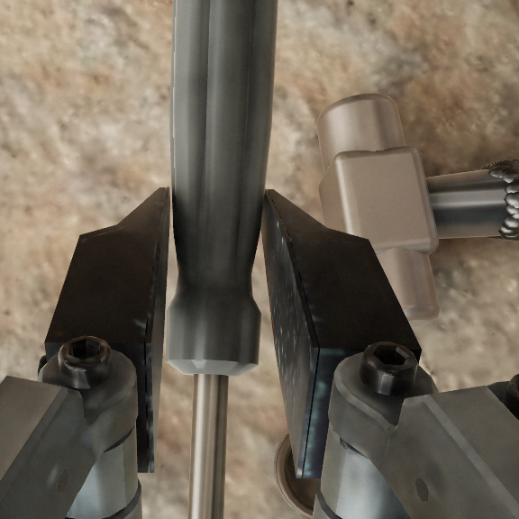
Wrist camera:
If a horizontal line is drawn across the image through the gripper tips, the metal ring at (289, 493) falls below it.
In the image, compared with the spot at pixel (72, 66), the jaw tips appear lower.
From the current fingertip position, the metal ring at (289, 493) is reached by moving 2.8 cm to the right, 11.5 cm down and 2.7 cm forward.
